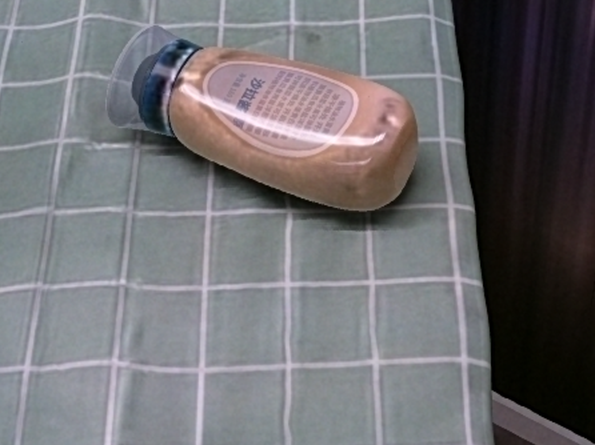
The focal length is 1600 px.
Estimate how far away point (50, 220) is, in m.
0.769
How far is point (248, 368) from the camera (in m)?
0.711
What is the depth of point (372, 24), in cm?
87.8
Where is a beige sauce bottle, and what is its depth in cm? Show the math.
Location: (230, 119)
Opposite edges: (110, 74), (414, 161)
Span in pixels = √((414 - 110)² + (161 - 74)²) = 316 px
Actual span ≈ 15.7 cm
Distance from the camera = focal length · actual span / span in pixels = 1600 · 15.7 / 316 = 79.5 cm
